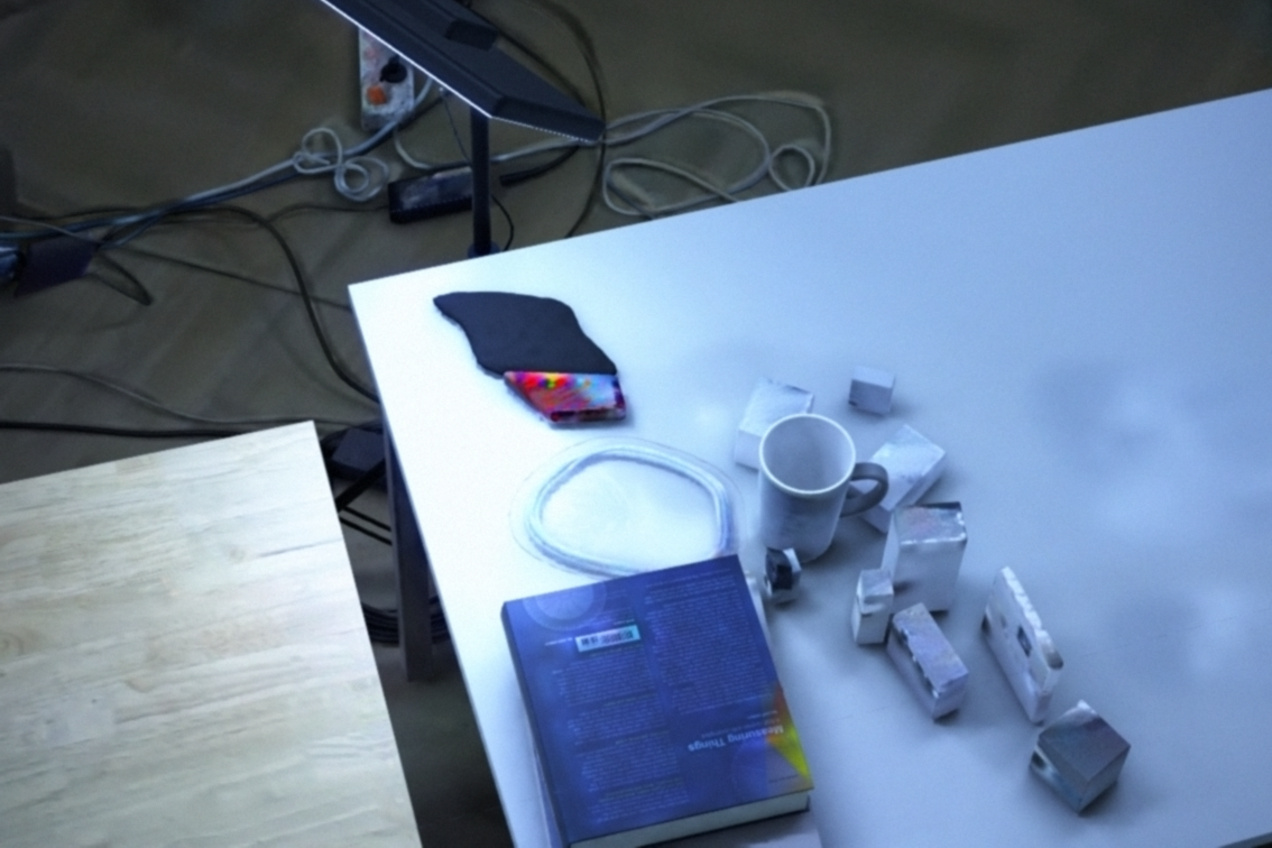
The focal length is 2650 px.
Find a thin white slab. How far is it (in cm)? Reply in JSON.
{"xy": [1005, 630], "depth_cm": 234.9}
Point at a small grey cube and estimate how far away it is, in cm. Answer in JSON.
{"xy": [1070, 745], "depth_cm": 227.7}
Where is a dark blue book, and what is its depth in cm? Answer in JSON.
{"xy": [620, 696], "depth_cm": 226.4}
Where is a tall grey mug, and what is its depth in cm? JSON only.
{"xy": [798, 472], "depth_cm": 243.9}
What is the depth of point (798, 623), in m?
2.404
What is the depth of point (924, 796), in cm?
231.0
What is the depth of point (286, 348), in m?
3.430
